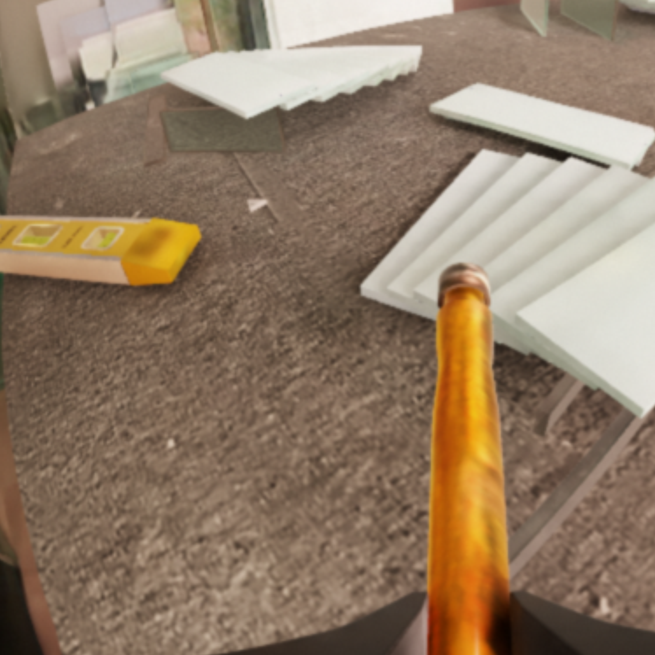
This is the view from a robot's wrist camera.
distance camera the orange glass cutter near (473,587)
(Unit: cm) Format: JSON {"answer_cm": 7.7}
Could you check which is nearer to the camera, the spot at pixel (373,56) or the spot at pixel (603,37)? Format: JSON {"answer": "spot at pixel (373,56)"}
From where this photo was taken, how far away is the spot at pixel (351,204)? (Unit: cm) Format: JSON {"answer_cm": 31.2}
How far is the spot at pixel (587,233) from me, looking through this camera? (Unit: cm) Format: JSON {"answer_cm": 22.1}
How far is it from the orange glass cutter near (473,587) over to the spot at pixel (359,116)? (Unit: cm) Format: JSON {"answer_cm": 38.5}
